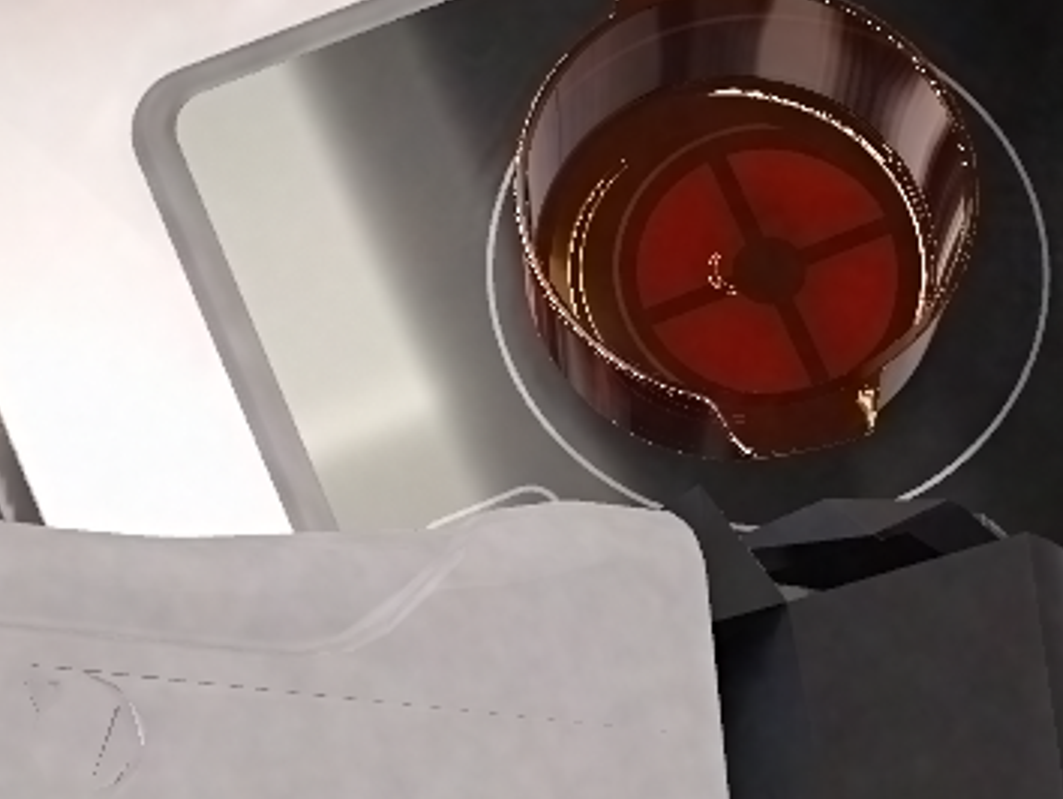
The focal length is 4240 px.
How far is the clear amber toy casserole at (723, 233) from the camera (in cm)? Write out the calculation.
Actual size ≈ 9.0 cm
Opposite edges: (607, 420), (864, 10)
Size in pixels = √((864 − 607)² + (420 − 10)²) = 484 px
Depth = focal length × actual size ÷ size in pixels = 4240 × 9.0 ÷ 484 = 78.8 cm
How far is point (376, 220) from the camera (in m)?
0.82
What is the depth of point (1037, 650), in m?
0.45
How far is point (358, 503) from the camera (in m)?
0.80
